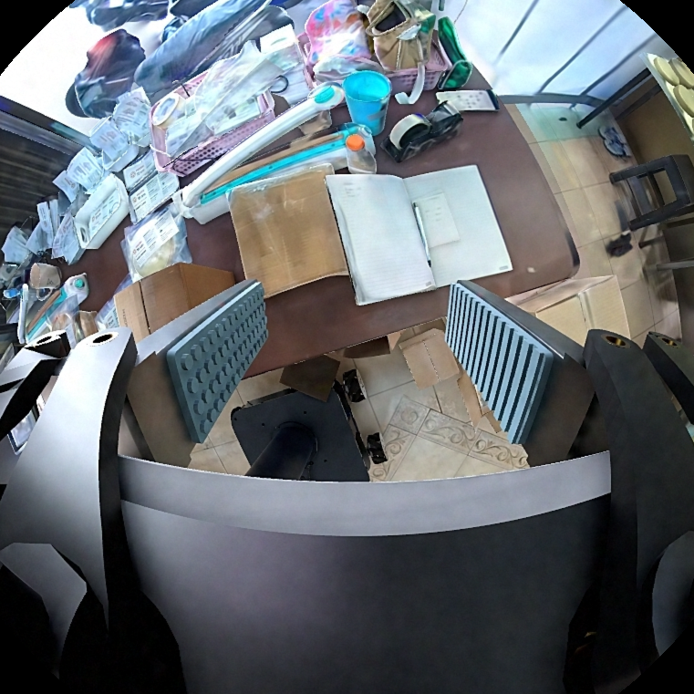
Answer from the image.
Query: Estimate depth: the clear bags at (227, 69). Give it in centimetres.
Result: 37.8
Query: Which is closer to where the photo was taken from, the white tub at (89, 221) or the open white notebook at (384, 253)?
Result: open white notebook
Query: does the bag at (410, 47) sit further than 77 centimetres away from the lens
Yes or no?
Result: No.
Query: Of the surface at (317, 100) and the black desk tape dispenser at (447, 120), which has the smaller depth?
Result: surface at (317, 100)
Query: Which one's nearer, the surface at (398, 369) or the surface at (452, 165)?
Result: surface at (452, 165)
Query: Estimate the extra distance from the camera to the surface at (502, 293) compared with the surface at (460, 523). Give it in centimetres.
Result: 55.3
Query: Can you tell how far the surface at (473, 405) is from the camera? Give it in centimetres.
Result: 115.6
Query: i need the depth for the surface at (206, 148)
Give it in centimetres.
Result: 52.2
